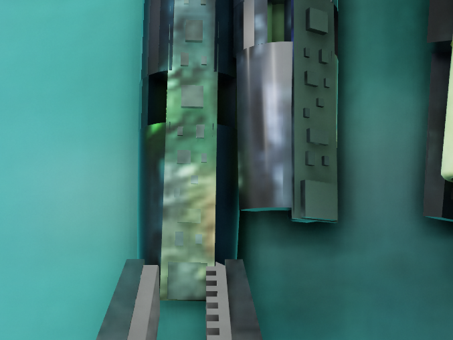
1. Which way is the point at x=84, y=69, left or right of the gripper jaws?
left
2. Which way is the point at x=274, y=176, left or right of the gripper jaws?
right
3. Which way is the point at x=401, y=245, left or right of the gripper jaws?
right
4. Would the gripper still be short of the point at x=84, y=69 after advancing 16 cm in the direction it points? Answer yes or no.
no
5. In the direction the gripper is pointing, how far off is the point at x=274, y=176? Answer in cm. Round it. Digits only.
1
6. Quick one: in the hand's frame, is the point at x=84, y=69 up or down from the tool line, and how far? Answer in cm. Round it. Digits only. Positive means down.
-4
